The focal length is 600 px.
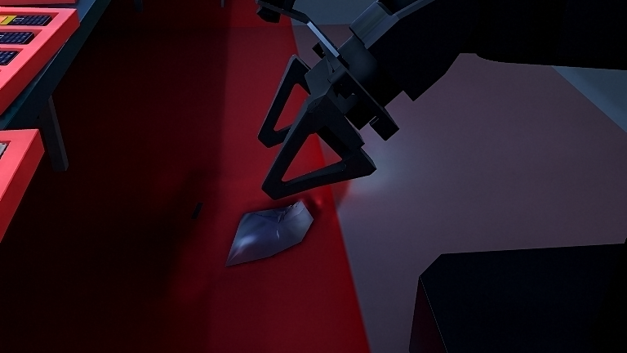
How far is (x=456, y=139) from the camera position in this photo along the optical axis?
2.106 m

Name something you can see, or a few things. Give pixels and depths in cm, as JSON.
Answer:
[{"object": "crumpled plastic bag", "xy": [270, 229], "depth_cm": 161.3}]

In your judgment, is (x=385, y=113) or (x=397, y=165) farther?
(x=397, y=165)

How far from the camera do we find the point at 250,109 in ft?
7.484

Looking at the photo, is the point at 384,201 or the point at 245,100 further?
the point at 245,100

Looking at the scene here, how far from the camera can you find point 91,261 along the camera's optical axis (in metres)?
1.547

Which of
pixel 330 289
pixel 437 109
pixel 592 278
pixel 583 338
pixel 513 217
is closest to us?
pixel 583 338

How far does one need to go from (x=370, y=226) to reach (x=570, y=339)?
72.1 centimetres

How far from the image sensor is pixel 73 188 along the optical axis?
182.7cm

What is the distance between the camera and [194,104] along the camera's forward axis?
2.317 m

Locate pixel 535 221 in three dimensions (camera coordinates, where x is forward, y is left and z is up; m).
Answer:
(1.712, -0.632, -0.126)

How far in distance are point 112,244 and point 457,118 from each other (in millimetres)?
1305

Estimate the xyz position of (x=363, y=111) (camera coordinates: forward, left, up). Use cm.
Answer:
(47.6, -4.0, 5.1)

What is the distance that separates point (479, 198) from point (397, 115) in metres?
0.570

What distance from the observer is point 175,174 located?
189.8cm

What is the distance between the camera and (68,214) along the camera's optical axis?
67.55 inches

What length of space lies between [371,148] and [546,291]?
3.271 feet

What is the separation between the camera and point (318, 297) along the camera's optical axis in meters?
1.448
